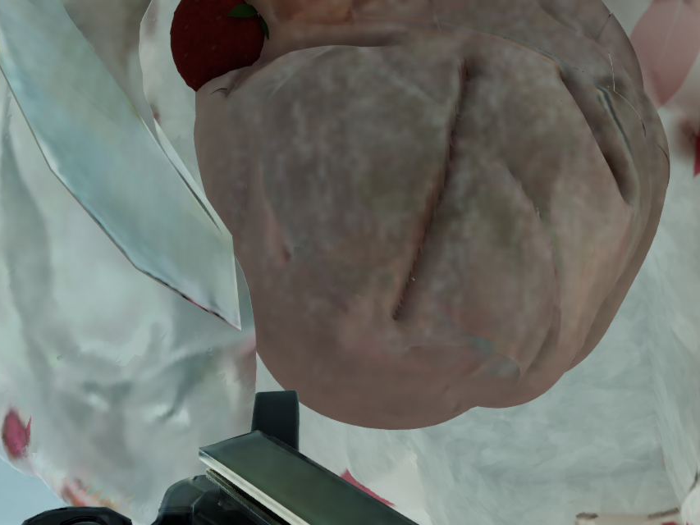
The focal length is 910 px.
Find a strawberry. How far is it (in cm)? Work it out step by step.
Position in the image: (227, 43)
Opposite edges: (172, 53), (256, 13)
Span in pixels = √((256 − 172)² + (53 − 13)²) = 93 px
Physical span ≈ 3.4 cm
Distance from the camera = focal length × physical span ÷ span in pixels = 910 × 3.4 ÷ 93 = 33.3 cm
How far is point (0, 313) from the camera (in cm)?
22.8
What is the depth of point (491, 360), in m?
0.228
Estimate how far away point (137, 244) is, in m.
0.178
